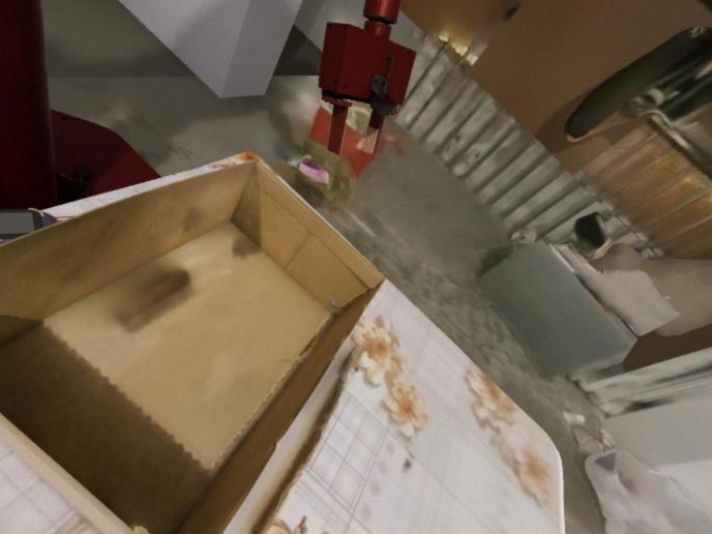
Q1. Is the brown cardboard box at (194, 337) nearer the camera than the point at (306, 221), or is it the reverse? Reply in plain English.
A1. The brown cardboard box at (194, 337) is closer to the camera.

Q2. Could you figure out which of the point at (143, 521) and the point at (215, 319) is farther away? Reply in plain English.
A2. It's the point at (215, 319).

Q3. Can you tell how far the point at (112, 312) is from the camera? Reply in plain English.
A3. Roughly 32.0 cm.

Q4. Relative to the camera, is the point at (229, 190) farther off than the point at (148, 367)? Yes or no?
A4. Yes.

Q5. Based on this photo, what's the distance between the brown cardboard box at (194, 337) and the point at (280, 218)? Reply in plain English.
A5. Straight line: 18.0 cm.

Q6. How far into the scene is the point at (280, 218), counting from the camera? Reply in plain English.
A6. It's 42.6 cm away.

